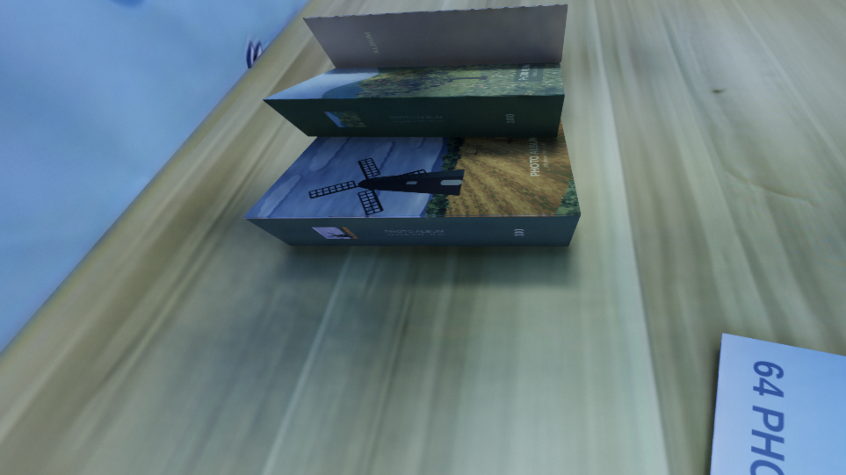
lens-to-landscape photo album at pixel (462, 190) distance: 0.226 m.
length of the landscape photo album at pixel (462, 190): 0.176 m.
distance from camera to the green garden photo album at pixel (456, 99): 0.235 m.
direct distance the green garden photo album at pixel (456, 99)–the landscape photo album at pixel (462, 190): 0.053 m.
